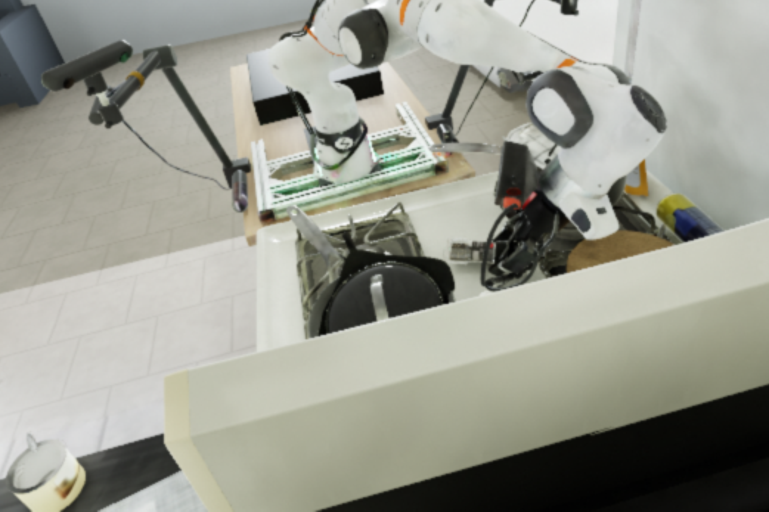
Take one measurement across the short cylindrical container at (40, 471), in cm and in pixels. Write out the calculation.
Actual size ≈ 10.9 cm
Edges: (14, 459), (79, 491)
Size in pixels = sqrt((79 - 14)^2 + (491 - 459)^2) = 72 px
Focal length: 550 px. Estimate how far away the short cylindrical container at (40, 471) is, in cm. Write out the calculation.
Depth = focal length * actual size / size in pixels = 550 * 10.9 / 72 = 83.3 cm
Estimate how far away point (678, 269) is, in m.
0.495
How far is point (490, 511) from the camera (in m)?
0.597
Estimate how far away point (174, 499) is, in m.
0.828
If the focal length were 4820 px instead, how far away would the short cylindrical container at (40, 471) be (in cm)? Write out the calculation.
Depth = focal length * actual size / size in pixels = 4820 * 10.9 / 72 = 729.7 cm
